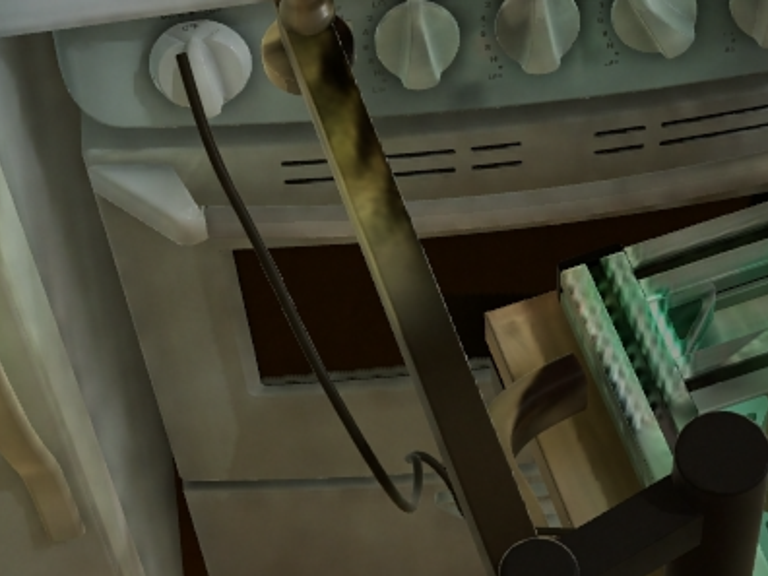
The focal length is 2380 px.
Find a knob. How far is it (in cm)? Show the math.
Pixel: (417, 55)
Edge pixels: (380, 19), (449, 63)
Apparent size = √((449 − 380)² + (63 − 19)²) = 82 px
True size ≈ 5.1 cm
Depth = focal length × true size / apparent size = 2380 × 5.1 / 82 = 148.0 cm
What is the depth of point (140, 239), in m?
1.605
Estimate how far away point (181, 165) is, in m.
1.525
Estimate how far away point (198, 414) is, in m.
1.823
